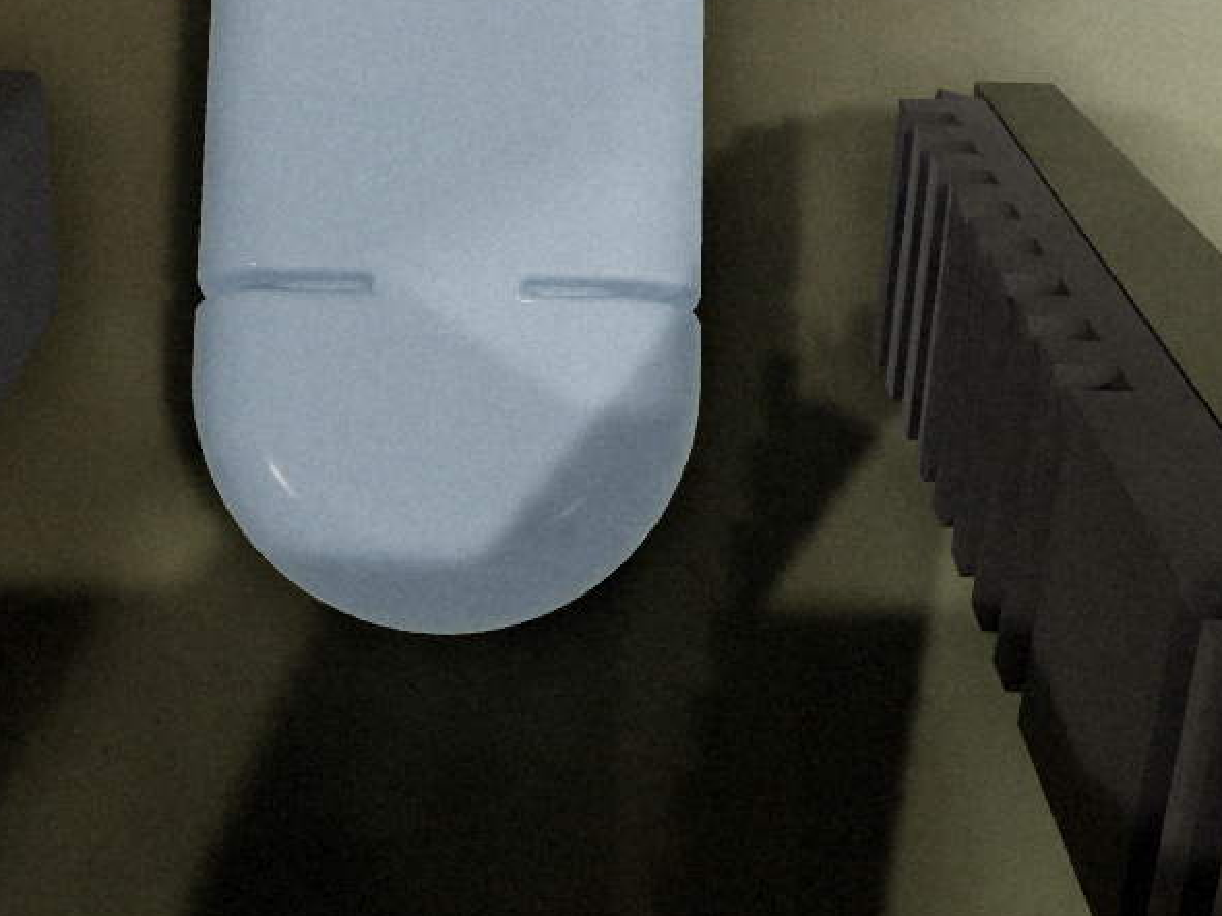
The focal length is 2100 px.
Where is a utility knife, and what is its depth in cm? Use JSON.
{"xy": [371, 29], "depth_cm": 9.7}
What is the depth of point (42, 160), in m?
0.094
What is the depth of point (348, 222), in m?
0.095
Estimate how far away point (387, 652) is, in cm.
10.3
